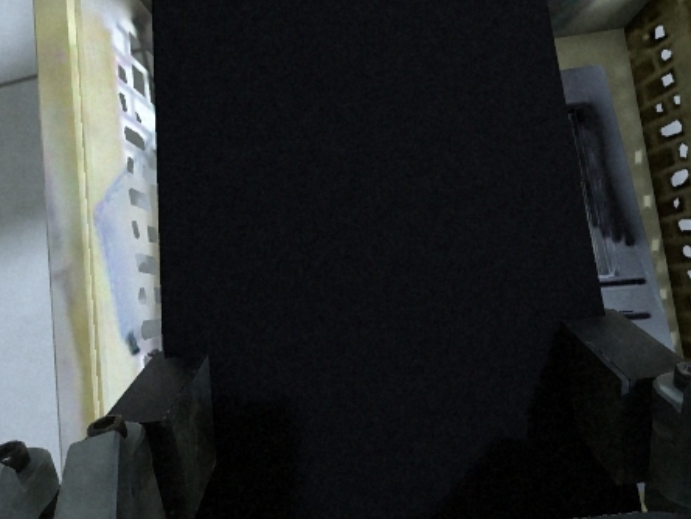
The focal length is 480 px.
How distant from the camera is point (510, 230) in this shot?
0.100 m

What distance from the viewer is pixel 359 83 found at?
105 mm

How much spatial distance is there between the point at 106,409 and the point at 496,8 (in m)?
0.168

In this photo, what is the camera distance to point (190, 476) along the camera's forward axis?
0.085m

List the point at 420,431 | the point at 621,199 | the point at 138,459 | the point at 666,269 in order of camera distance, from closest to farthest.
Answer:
the point at 138,459
the point at 420,431
the point at 621,199
the point at 666,269

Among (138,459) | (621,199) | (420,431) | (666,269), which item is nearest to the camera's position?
(138,459)

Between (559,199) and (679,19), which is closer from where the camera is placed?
(559,199)

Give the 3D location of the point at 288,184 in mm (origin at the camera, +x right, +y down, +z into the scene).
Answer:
(-12, -16, 103)

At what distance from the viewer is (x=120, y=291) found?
184mm

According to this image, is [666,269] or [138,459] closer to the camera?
[138,459]

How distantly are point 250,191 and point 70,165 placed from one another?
104 millimetres

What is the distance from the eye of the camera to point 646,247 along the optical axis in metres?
0.245

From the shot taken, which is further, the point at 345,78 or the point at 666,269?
the point at 666,269

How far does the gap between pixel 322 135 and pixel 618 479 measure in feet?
0.279

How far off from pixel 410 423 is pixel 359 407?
0.035ft

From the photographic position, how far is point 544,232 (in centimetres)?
10.0

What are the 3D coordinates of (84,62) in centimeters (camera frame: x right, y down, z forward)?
(-9.8, -7.4, 18.0)

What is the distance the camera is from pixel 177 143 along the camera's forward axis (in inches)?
4.13

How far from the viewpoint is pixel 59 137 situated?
17.2cm

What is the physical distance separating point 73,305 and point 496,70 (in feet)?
0.497

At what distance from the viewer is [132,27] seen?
0.726 ft

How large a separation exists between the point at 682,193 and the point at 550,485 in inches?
9.78

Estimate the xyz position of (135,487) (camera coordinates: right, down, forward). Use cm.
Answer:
(-2.9, 3.2, 6.7)
